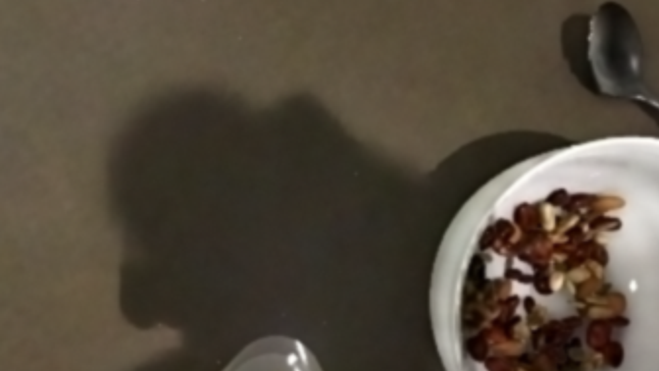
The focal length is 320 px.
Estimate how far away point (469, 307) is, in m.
0.18
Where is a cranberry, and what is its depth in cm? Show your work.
Pixel: (605, 336)
Endpoints: (602, 285), (604, 364)
Apparent size = √((604 - 602)² + (364 - 285)²) = 79 px
Real size ≈ 4.5 cm
Depth = focal length · real size / apparent size = 320 · 4.5 / 79 = 18.2 cm
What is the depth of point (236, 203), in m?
0.21
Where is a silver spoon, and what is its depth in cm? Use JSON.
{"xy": [616, 42], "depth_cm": 20.7}
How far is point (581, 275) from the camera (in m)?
0.19
